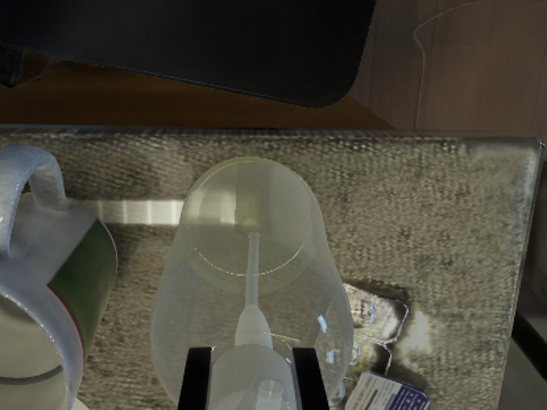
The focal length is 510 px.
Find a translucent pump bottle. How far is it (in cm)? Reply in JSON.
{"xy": [251, 266], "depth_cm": 16.2}
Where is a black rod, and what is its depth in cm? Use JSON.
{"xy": [542, 357], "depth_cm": 86.3}
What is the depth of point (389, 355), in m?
0.303
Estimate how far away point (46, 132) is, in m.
0.277
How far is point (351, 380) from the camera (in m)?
0.312
